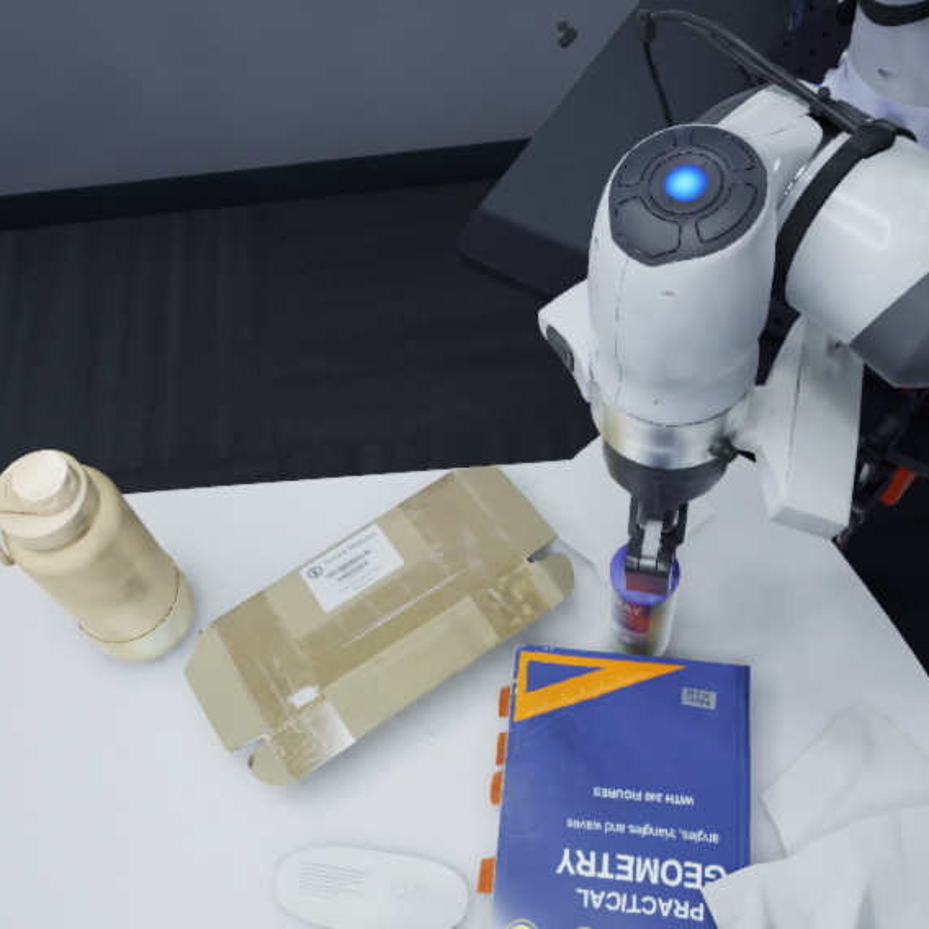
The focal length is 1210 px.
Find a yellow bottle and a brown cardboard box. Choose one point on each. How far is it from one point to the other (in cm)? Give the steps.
Yellow bottle: pixel (112, 578), depth ≈ 90.8 cm
Brown cardboard box: pixel (406, 596), depth ≈ 97.4 cm
Offset in the image plane ≈ 22.1 cm
Depth offset = 97.4 - 90.8 = 6.6 cm
Distance = √(offset in the image plane² + depth offset²) = √(22.1² + 6.6²) = 23.1 cm
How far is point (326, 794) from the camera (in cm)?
96.8
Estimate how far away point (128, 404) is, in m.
2.044
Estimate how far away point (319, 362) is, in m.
2.040
